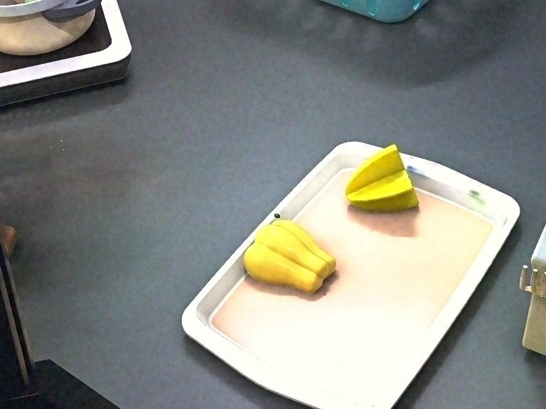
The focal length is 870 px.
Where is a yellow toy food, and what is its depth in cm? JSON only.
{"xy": [382, 180], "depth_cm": 61.7}
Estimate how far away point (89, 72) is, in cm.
75.0
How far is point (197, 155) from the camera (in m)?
0.701
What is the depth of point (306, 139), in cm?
70.4
